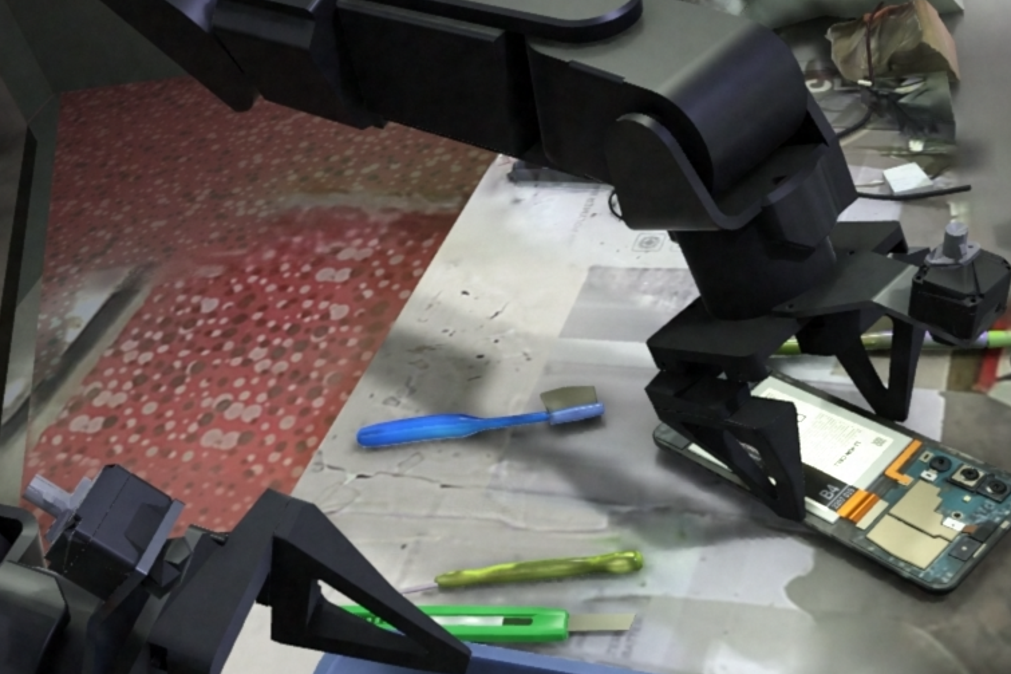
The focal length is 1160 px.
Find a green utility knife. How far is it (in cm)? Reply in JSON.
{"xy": [525, 625], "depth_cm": 53.2}
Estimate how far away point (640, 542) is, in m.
0.56
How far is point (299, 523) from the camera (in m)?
0.39
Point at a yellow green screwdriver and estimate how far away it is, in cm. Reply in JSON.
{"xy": [516, 571], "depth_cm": 55.2}
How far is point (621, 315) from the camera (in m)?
0.68
